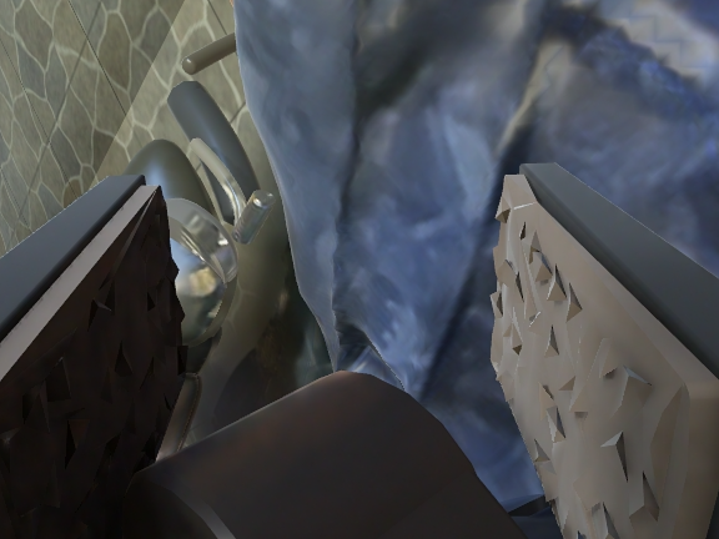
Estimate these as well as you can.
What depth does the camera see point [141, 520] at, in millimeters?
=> 52 millimeters.
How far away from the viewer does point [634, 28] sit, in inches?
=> 4.7 inches.
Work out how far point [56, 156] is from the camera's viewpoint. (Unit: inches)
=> 68.8 inches.
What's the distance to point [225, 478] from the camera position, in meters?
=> 0.046 meters.
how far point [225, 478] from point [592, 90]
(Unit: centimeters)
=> 10.7 centimeters.
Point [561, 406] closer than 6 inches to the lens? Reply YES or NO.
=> YES.
